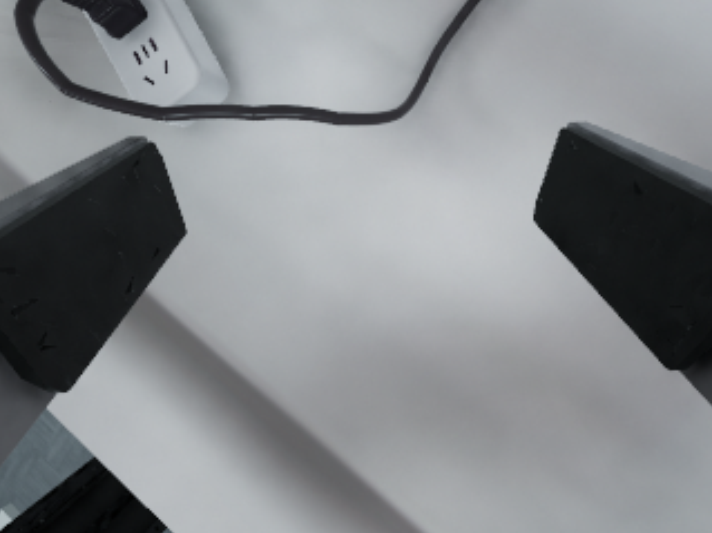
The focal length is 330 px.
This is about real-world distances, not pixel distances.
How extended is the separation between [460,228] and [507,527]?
0.201 m

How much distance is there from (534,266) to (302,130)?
0.168 m

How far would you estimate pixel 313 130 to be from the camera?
0.681ft

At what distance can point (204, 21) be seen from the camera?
0.207 metres

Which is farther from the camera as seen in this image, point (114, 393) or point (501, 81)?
point (114, 393)

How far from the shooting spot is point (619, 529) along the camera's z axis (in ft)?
0.731

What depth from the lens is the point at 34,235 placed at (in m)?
0.044

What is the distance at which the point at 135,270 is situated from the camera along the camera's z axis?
0.064 m

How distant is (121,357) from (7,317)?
0.977 ft

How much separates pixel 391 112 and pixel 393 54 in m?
0.067

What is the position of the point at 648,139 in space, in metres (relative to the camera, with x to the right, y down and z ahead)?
(0.157, -0.070, 0.168)

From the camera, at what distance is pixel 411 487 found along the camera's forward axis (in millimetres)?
251

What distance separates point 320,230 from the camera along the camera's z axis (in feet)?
0.731

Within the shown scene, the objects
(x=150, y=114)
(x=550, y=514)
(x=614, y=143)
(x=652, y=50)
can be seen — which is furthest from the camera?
(x=550, y=514)

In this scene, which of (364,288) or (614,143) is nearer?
(614,143)

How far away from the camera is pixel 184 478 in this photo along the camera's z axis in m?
0.301

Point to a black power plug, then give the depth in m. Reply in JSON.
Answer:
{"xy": [123, 7], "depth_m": 0.158}

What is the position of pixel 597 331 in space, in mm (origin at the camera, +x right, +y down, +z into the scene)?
(141, 34, 198)
